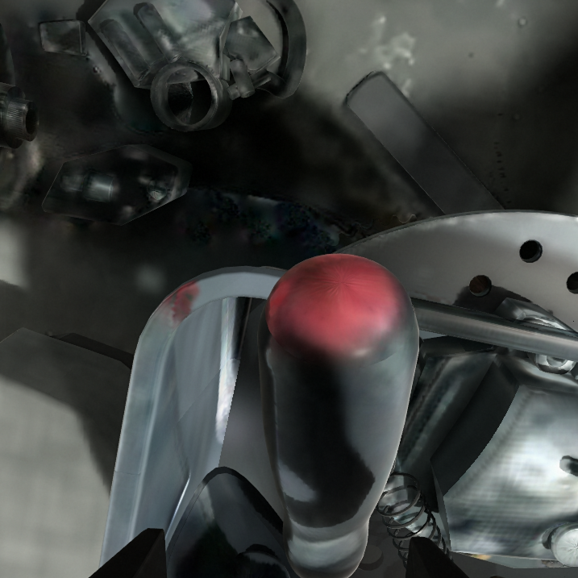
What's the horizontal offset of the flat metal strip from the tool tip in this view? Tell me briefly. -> From here, 3.0 inches to the right.
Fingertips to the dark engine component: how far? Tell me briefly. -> Close to 12.0 inches.
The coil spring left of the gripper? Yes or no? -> No.
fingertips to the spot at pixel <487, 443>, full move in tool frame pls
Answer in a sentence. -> Move 1.9 inches to the right, 0.4 inches down and 2.0 inches forward.
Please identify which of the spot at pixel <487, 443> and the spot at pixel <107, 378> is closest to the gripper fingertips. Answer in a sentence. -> My pick is the spot at pixel <487, 443>.
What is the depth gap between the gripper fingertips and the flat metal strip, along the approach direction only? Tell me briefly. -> Approx. 13.3 inches.
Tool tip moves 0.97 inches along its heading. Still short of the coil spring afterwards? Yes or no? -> Yes.
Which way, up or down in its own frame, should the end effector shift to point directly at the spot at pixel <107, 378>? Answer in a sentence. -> For pointing at the spot at pixel <107, 378>, the required vertical shift in the gripper's frame is down.
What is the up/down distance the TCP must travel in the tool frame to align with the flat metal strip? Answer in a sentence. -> The flat metal strip is 0.5 inches up.
